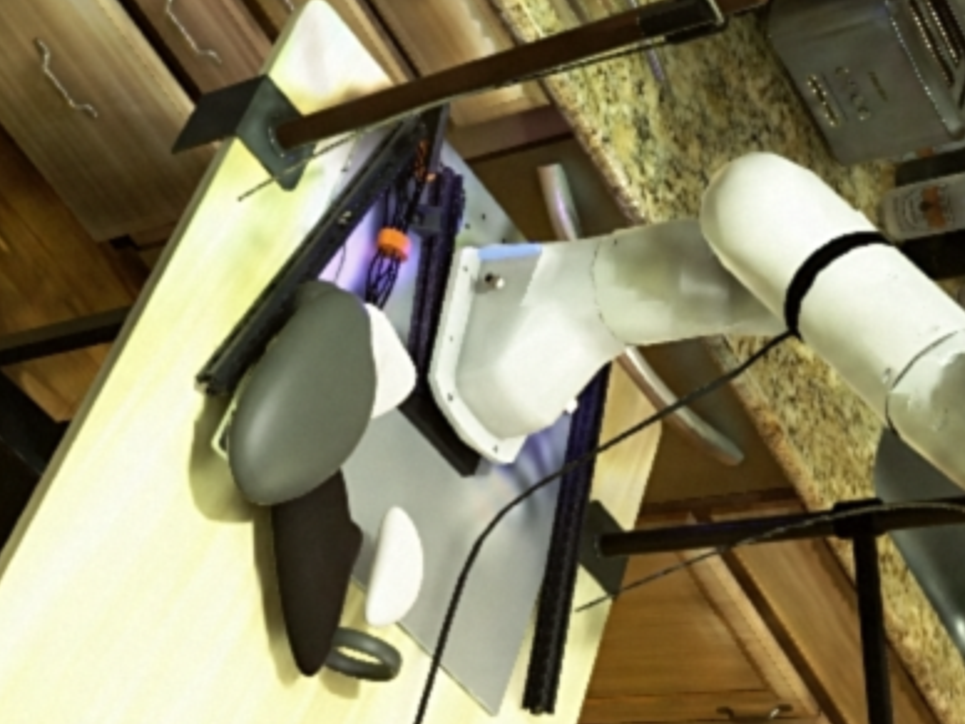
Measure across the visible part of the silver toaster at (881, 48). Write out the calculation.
True span ~ 25.6 cm
Edge pixels: (793, 91), (962, 10)
Apparent span = sqrt((962 - 793)**2 + (91 - 10)**2) = 187 px
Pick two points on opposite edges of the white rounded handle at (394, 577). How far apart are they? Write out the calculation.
True span ~ 9.9 cm
Edge pixels: (384, 626), (407, 517)
Apparent span = sqrt((407 - 384)**2 + (626 - 517)**2) = 111 px
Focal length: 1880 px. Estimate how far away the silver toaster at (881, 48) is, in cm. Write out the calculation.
Distance = focal length * true span / apparent span = 1880 * 25.6 / 187 = 257.4 cm
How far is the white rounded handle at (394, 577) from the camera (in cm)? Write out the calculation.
Distance = focal length * true span / apparent span = 1880 * 9.9 / 111 = 167.7 cm
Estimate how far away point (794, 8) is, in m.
2.445
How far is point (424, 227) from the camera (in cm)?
182.7
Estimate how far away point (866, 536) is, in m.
1.811
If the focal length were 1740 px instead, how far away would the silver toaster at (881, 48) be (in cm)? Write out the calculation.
Distance = focal length * true span / apparent span = 1740 * 25.6 / 187 = 238.2 cm
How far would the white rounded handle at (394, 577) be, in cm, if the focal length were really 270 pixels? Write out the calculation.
Distance = focal length * true span / apparent span = 270 * 9.9 / 111 = 24.1 cm
